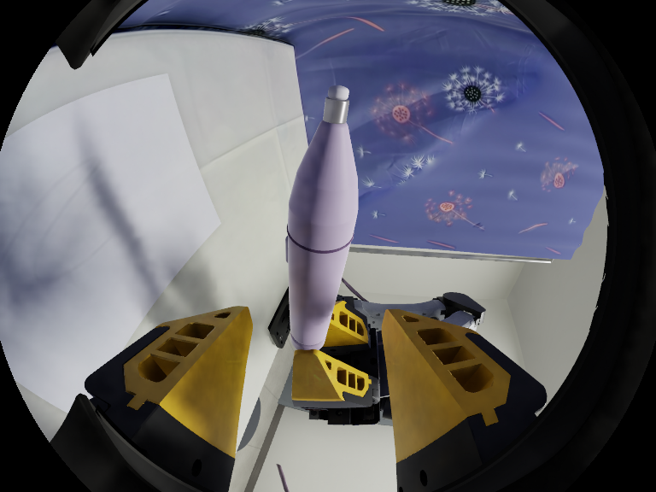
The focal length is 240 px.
Question: What's the camera's distance to the light purple tapered cylinder at (311, 284)? Round it.
Answer: 0.08 m

Question: I need the depth offset of point (258, 212) relative to point (195, 304), please. Round it.
Answer: 0.14 m

Question: I want to know how far the light purple tapered cylinder at (311, 284) is from point (195, 304). Round it.
Answer: 0.24 m

Question: distance camera point (141, 278)
Round it.
Answer: 0.18 m

Question: What is the distance between the camera and point (426, 305)? Round it.
Answer: 0.46 m

Question: What's the range from the camera to point (176, 101)? Round it.
Answer: 0.19 m

